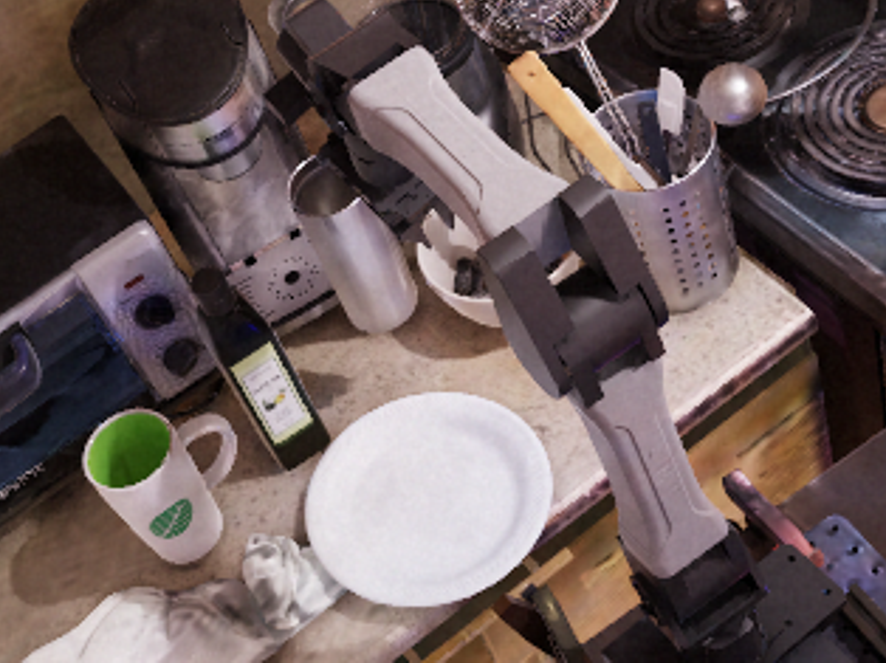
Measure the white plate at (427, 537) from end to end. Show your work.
Physical span ≈ 21.9 cm
Edges: (305, 499), (549, 499)
Span in pixels = 549 - 305 = 244 px
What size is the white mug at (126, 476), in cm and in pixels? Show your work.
Physical span ≈ 11.8 cm
Edges: (82, 468), (208, 491)
Span in pixels = sqrt((208 - 82)^2 + (491 - 468)^2) = 128 px
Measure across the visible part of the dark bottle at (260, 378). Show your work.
Physical span ≈ 5.7 cm
Edges: (234, 394), (290, 361)
Span in pixels = sqrt((290 - 234)^2 + (394 - 361)^2) = 65 px
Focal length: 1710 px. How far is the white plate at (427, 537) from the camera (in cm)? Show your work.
Distance from the camera = focal length * physical span / span in pixels = 1710 * 21.9 / 244 = 153.5 cm
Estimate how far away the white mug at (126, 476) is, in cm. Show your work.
Distance from the camera = focal length * physical span / span in pixels = 1710 * 11.8 / 128 = 157.6 cm
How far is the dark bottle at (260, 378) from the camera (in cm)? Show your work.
Distance from the camera = focal length * physical span / span in pixels = 1710 * 5.7 / 65 = 150.0 cm
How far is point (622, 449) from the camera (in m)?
1.156
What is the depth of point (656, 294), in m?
1.098
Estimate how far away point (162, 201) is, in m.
1.671
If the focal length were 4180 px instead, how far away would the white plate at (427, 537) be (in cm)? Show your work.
Distance from the camera = focal length * physical span / span in pixels = 4180 * 21.9 / 244 = 375.2 cm
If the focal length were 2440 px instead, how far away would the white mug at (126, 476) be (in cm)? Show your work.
Distance from the camera = focal length * physical span / span in pixels = 2440 * 11.8 / 128 = 224.9 cm
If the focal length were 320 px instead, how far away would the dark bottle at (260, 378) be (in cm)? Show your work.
Distance from the camera = focal length * physical span / span in pixels = 320 * 5.7 / 65 = 28.1 cm
